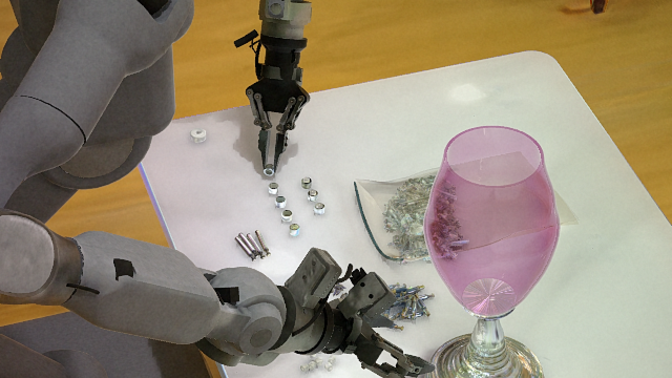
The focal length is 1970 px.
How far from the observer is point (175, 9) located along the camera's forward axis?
2.07m

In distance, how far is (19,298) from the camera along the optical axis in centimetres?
191.8

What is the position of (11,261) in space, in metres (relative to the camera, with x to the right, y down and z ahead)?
(-0.314, 0.070, 1.900)

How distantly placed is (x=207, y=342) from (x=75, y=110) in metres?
0.34

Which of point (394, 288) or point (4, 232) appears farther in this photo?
point (394, 288)

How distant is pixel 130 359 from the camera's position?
2.91 meters

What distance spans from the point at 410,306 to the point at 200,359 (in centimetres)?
40.1

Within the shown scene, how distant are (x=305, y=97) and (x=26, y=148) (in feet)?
3.12

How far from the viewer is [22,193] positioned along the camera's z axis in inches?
93.90

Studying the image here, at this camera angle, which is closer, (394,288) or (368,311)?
(368,311)

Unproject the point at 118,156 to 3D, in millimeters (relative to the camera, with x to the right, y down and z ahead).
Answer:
(-263, -39, 2377)

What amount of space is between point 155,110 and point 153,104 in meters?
0.01

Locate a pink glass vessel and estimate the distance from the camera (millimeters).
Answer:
(483,181), 2473 millimeters

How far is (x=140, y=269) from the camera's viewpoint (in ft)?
6.66

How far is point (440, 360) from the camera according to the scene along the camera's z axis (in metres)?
2.58

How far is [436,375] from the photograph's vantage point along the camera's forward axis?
2.56 metres

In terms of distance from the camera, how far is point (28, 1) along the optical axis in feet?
7.09

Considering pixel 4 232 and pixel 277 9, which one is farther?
pixel 277 9
